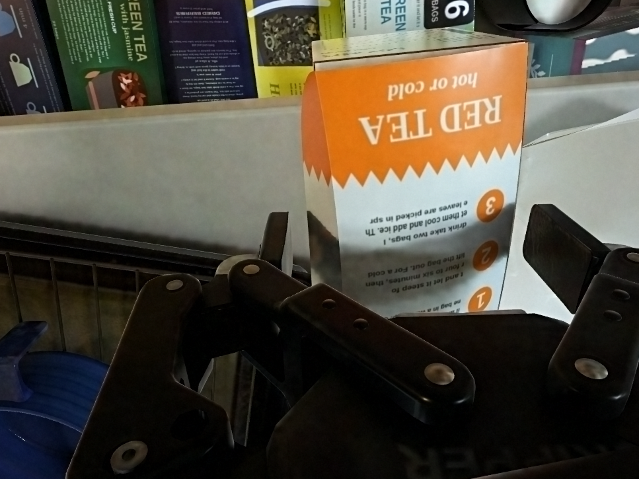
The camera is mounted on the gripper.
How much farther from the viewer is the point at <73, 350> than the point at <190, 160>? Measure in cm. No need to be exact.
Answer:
6 cm.
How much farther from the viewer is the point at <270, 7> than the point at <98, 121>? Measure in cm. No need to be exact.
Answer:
9 cm.
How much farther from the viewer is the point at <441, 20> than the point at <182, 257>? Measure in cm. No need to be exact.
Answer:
7 cm.
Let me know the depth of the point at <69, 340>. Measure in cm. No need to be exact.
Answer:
29 cm.
